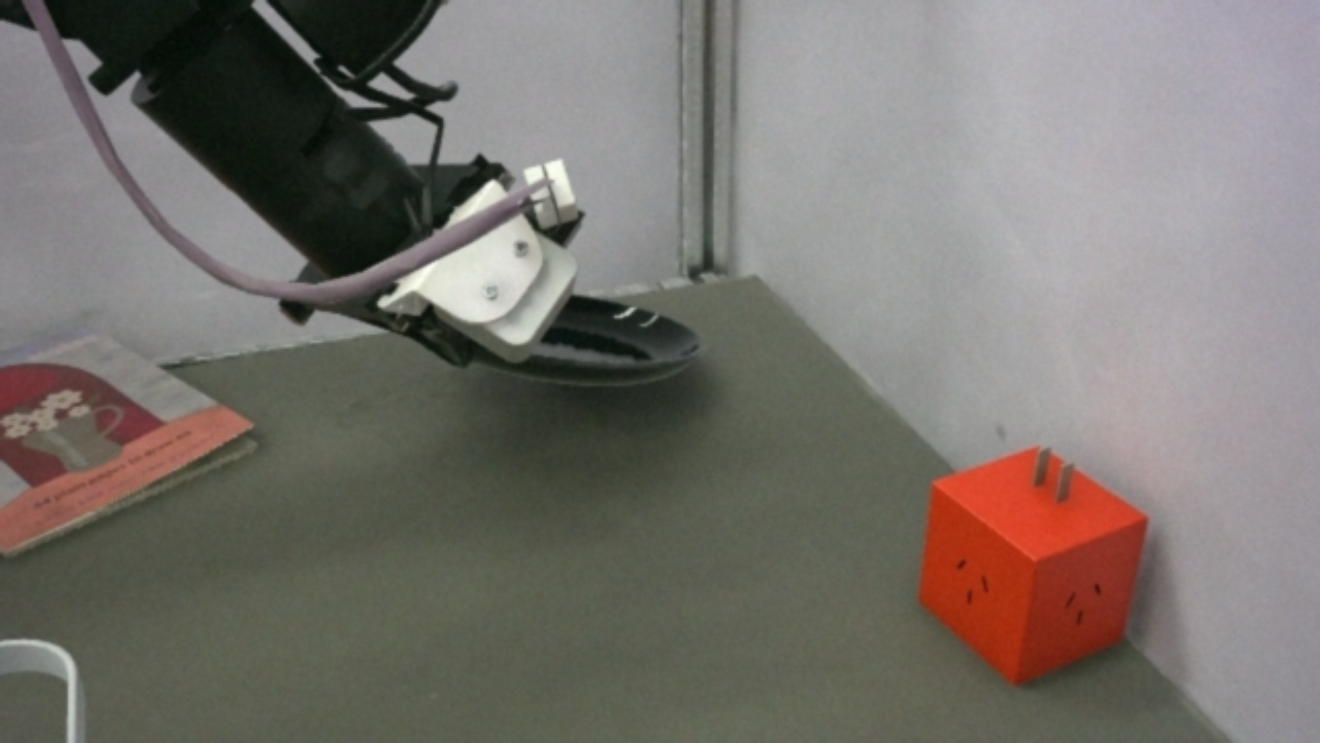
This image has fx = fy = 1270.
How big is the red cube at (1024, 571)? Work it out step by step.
Actual span ≈ 9.4 cm
Edge pixels: (1002, 676), (1051, 452)
Apparent span = √((1051 - 1002)² + (676 - 452)²) = 229 px
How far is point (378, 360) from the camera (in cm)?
73.0
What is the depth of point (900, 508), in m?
0.598
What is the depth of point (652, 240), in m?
0.899
